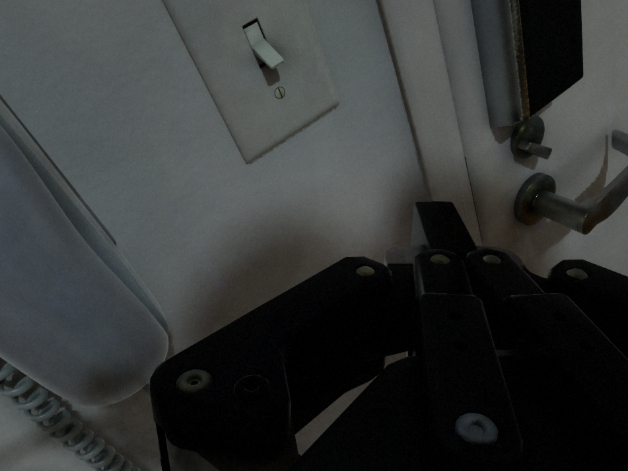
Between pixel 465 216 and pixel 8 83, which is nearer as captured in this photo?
pixel 8 83

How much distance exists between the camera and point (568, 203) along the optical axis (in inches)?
18.03

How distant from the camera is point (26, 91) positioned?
24.4cm

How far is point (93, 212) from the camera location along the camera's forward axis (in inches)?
11.01

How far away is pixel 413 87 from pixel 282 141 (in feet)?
0.323

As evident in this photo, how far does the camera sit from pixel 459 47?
374 mm

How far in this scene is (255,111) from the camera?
30.0cm

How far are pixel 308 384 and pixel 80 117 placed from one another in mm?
206

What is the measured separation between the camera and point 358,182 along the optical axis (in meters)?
0.368

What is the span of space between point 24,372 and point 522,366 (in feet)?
0.686

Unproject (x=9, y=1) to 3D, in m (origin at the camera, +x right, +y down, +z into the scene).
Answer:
(-0.127, -0.098, 0.227)

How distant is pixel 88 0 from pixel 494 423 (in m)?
0.248

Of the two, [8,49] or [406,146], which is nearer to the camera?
[8,49]

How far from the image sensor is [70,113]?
0.842 ft

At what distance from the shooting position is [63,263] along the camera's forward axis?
0.203 metres

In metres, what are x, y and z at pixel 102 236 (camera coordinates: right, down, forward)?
(-0.098, 0.001, 0.250)

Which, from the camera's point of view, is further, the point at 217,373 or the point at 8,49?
the point at 8,49
